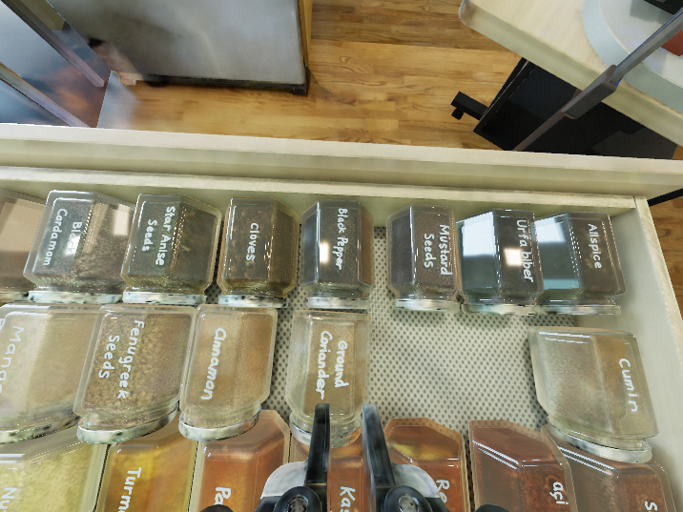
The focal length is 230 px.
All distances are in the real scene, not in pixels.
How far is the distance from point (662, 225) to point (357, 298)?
189.8 cm

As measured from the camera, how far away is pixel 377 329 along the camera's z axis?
0.25m

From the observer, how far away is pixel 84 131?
0.17m

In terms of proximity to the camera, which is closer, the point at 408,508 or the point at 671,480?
the point at 408,508

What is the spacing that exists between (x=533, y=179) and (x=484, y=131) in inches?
26.53

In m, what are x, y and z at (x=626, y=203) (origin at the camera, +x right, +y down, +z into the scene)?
(0.270, -0.049, 0.220)

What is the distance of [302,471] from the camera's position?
70 millimetres

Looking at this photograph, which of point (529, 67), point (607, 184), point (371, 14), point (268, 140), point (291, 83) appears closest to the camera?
point (268, 140)

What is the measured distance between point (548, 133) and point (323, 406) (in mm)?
500

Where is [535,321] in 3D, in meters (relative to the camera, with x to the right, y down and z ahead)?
(0.225, 0.078, 0.265)

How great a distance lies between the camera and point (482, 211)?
23.3cm

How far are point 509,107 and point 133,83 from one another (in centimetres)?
168.9

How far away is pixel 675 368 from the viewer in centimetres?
19.0

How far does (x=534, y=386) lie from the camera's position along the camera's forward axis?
24.9 centimetres

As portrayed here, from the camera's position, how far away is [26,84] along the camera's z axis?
0.88 meters

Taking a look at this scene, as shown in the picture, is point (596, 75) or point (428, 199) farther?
point (596, 75)

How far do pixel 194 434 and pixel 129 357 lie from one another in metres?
0.08

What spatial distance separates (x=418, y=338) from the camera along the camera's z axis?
25.3cm

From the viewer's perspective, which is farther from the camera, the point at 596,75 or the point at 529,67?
the point at 529,67

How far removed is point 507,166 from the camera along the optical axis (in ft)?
0.61

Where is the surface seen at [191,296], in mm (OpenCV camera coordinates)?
(-137, 38, 205)

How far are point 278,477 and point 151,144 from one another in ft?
0.72

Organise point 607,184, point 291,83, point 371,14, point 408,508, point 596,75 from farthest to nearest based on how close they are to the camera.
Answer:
point 371,14, point 291,83, point 596,75, point 607,184, point 408,508
